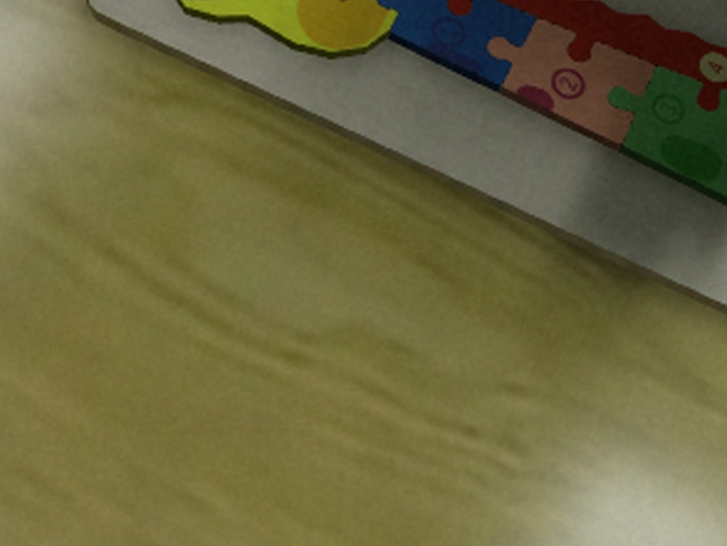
The camera sees pixel (565,154) at a depth of 37 cm.
Pixel (476,532) has a depth from the camera of 34 cm.
The distance between the lens and pixel (466,416) is 35 cm.
Pixel (661,500) appears at a camera distance of 34 cm.
The range from the camera to pixel (476,25) is 38 cm.
A straight line from pixel (476,532) to pixel (466,416) would be 3 cm long.
The distance from the camera to pixel (419,463) comes out to 34 cm.
The distance from pixel (661,500) to pixel (476,25) is 15 cm.
